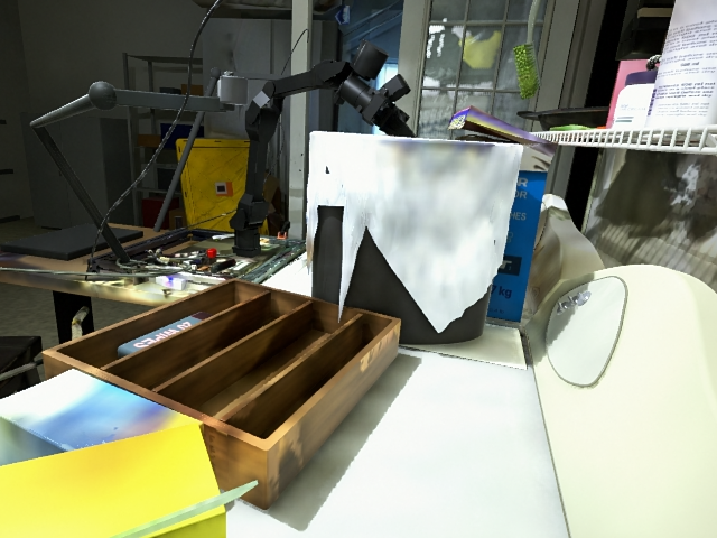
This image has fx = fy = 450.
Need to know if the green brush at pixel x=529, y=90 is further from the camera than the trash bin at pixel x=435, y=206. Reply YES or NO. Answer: YES
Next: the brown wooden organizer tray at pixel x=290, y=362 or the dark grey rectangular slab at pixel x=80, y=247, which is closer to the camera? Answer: the brown wooden organizer tray
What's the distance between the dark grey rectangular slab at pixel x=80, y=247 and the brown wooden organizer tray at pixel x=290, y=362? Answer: 110.9 centimetres
